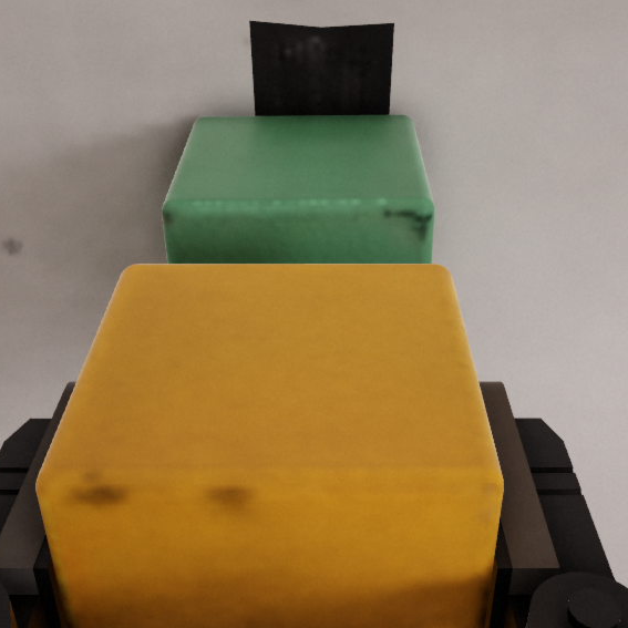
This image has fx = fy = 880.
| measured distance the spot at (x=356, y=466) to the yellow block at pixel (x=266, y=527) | 0.4 inches |
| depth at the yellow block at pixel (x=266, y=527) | 3.5 inches |
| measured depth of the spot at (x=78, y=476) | 3.4 inches |
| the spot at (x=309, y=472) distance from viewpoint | 3.4 inches |
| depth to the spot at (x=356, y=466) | 3.4 inches |
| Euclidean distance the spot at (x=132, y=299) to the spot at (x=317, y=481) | 1.7 inches |
